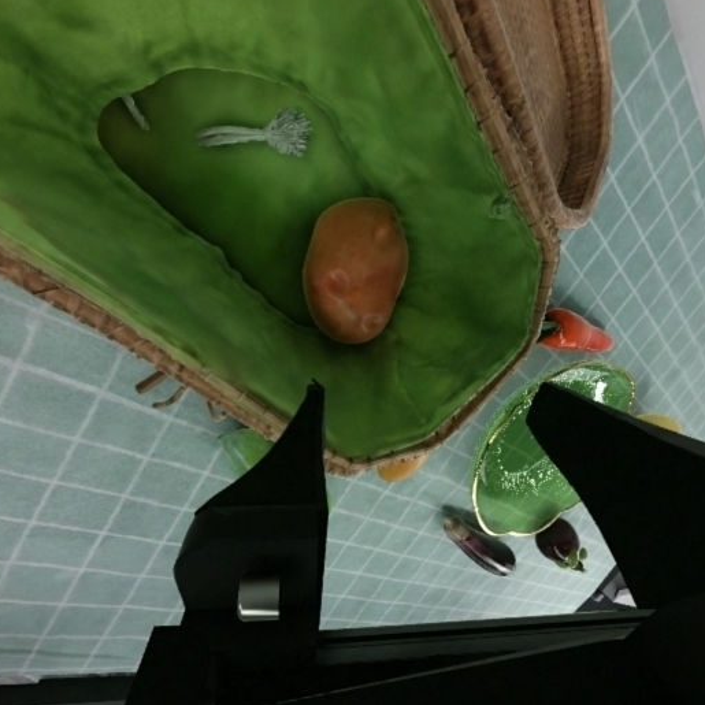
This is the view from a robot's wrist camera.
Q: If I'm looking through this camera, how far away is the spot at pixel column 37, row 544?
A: I'd say 8.8in.
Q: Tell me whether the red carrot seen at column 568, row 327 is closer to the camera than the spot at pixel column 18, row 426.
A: nope
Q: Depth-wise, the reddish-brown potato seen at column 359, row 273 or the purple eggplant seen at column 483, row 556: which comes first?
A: The reddish-brown potato is in front.
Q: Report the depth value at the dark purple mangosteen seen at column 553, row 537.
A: 18.2in from the camera.
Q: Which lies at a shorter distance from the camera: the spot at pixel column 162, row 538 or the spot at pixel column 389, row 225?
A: It looks like the spot at pixel column 389, row 225 is nearer.
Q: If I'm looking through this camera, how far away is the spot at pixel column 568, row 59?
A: It's roughly 9.6in from the lens.
